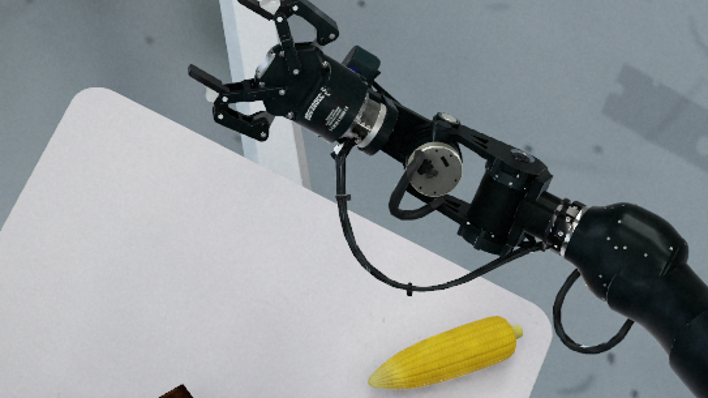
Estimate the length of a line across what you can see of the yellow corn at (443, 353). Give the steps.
Real span ≈ 5.0 cm
Edges: (437, 334), (453, 378)
Span in the image = √((453 - 437)² + (378 - 334)²) = 47 px
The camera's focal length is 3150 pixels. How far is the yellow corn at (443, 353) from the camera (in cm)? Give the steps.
Distance = focal length × real span / span in the image = 3150 × 5.0 / 47 = 335.1 cm
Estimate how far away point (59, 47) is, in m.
4.412
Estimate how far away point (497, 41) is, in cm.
467.3
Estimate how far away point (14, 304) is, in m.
3.314
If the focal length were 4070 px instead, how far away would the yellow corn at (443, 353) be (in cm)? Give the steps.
Distance = focal length × real span / span in the image = 4070 × 5.0 / 47 = 433.0 cm
